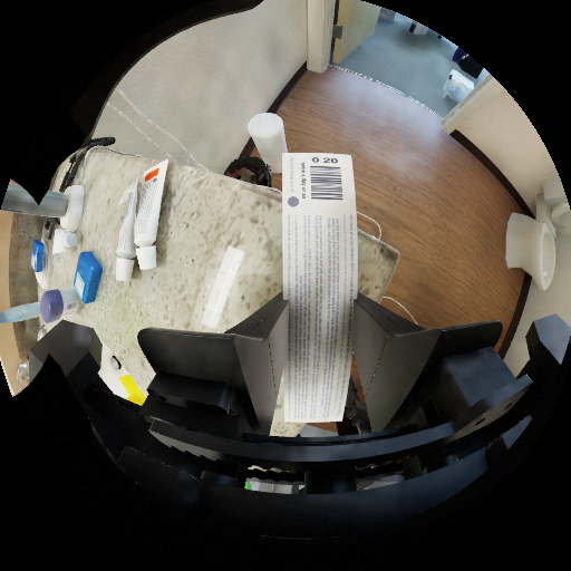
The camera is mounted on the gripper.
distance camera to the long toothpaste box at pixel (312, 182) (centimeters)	8.4
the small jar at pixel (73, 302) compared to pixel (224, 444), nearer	pixel (224, 444)
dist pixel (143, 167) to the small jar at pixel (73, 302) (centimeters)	18.9
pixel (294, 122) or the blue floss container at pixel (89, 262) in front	blue floss container at pixel (89, 262)
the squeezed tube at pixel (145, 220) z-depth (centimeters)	13.6
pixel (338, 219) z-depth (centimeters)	8.5
